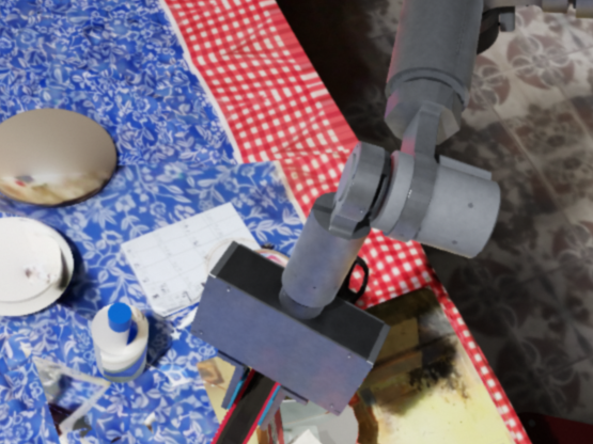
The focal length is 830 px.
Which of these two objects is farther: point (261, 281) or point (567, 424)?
point (567, 424)

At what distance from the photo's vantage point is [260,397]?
2.536ft

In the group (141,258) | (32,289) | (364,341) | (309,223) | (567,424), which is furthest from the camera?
(567,424)

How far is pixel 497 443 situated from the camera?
98.1 cm

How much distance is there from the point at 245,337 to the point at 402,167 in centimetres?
21.6

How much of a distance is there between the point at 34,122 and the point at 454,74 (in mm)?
673

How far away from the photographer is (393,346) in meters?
1.02

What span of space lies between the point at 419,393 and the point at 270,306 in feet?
1.40

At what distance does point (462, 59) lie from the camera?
57.9 cm

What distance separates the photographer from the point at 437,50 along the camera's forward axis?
1.885 feet

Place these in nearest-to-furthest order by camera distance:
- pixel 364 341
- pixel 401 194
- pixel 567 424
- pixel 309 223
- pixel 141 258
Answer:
1. pixel 401 194
2. pixel 309 223
3. pixel 364 341
4. pixel 141 258
5. pixel 567 424

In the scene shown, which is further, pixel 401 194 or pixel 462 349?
pixel 462 349

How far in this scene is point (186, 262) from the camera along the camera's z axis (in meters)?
1.03

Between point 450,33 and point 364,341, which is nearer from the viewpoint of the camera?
point 450,33

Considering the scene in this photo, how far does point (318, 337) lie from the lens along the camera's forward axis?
62.7cm

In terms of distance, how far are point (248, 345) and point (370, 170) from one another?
21.4 cm

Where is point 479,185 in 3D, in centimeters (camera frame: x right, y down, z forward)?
(11.8, -2.4, 53.7)

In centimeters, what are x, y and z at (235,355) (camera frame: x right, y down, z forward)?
(-5.1, 11.2, 68.4)

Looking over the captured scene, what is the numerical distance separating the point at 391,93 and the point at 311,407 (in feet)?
1.31

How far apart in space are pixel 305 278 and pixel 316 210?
55 mm

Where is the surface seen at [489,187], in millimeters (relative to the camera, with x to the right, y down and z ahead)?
(125, -22, 539)

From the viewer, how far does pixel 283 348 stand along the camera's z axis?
65.2 cm

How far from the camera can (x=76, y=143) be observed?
1.07m
